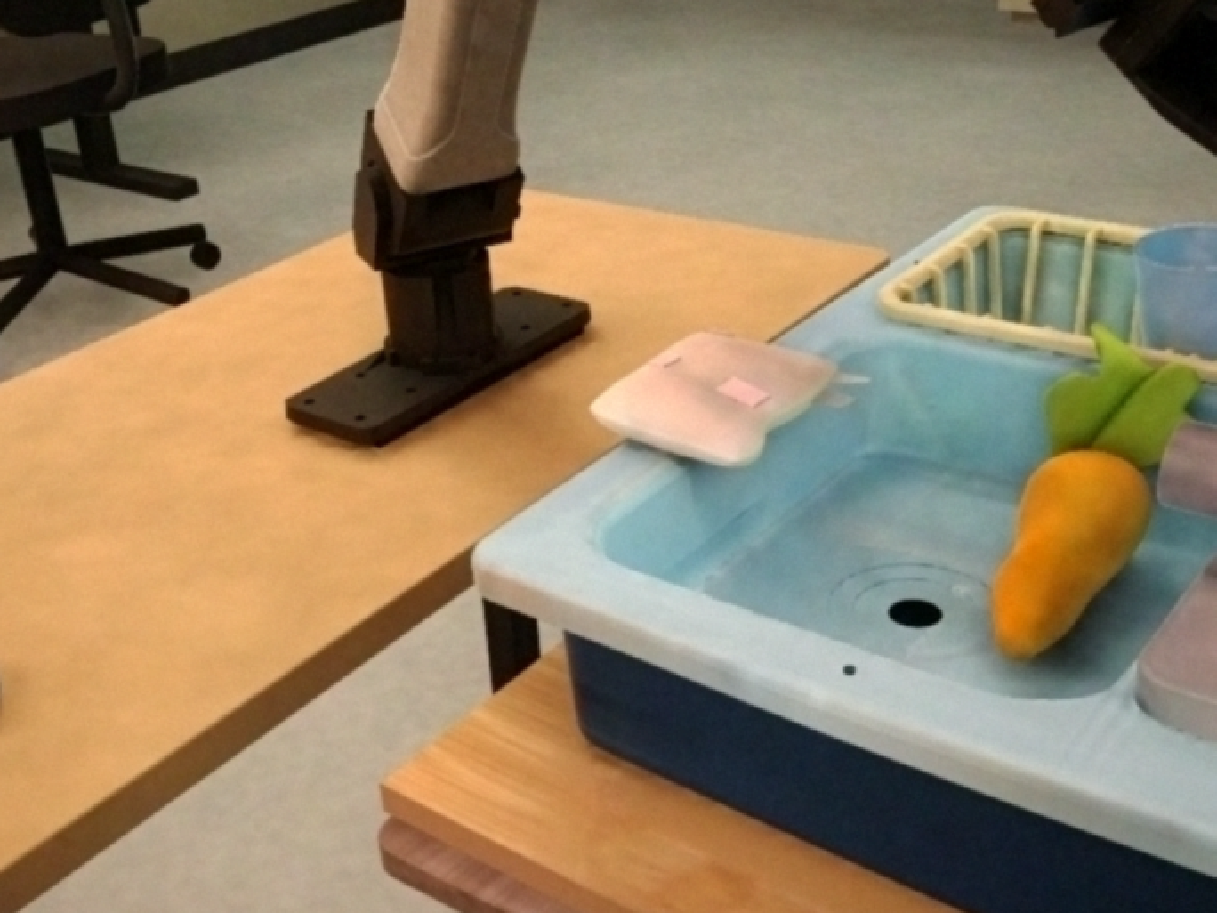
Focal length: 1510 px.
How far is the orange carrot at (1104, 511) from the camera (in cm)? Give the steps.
Actual size: about 4.3 cm
Edges: (1028, 480), (1147, 529)
Apparent size = sqrt((1147 - 1028)^2 + (529 - 480)^2) = 129 px
Depth = focal length * actual size / apparent size = 1510 * 4.3 / 129 = 50.3 cm
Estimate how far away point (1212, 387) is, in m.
0.557
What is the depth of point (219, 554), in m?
0.727
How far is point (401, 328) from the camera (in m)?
0.855
